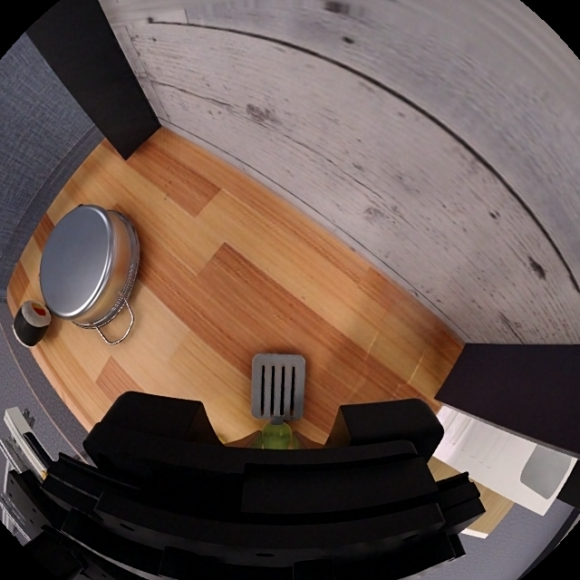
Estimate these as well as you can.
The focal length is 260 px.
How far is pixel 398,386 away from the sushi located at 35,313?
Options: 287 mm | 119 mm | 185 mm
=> 287 mm
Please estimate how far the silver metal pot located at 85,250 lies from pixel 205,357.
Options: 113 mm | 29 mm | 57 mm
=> 113 mm
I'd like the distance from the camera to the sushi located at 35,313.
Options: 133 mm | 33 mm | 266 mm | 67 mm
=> 133 mm
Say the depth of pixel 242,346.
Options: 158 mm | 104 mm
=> 158 mm
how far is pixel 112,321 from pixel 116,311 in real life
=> 10 mm
